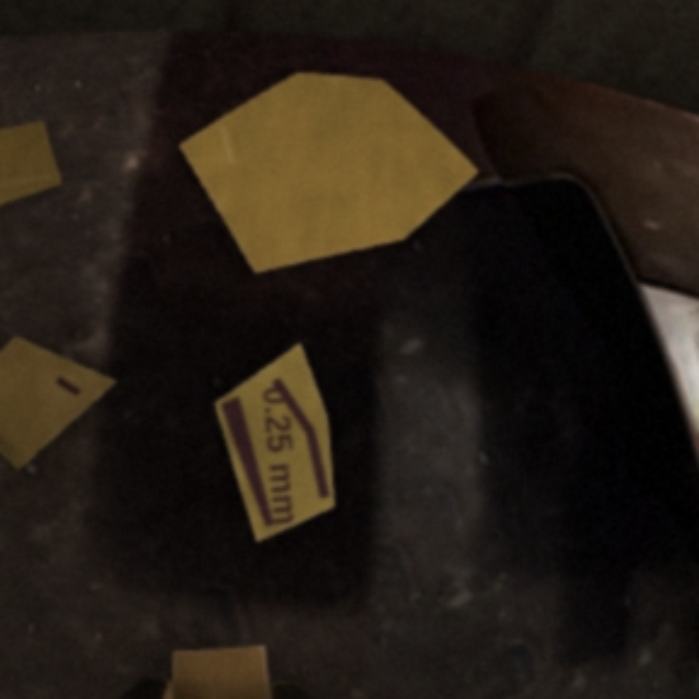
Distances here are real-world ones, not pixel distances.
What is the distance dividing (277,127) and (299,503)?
4.05 inches

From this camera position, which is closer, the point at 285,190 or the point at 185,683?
the point at 185,683

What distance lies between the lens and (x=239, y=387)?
0.417 ft

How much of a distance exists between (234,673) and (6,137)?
157mm

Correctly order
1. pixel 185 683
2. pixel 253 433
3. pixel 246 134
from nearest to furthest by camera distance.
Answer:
pixel 185 683, pixel 253 433, pixel 246 134

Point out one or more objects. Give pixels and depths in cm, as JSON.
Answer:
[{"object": "yellow four-sided scrap", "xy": [35, 389], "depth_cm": 11.8}, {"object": "lettered yellow scrap", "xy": [277, 425], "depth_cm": 12.6}, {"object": "wide yellow scrap", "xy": [311, 129], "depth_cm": 15.1}, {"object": "square yellow tape scrap", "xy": [30, 168], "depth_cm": 13.5}]

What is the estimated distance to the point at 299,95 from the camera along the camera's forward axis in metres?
0.15

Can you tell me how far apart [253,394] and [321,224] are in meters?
0.05

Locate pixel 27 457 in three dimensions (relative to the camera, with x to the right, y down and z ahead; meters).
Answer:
(-0.075, 0.027, 0.114)

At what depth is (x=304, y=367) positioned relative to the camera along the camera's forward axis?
131 mm

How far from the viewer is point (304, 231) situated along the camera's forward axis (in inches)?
5.56

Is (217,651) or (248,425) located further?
(248,425)

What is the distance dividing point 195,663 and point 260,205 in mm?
110

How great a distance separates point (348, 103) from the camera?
0.16m

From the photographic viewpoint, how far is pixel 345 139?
0.497 ft

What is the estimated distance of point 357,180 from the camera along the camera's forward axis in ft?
0.48

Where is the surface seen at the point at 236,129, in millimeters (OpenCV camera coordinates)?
(-31, -63, 147)

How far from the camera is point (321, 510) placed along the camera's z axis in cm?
12.2
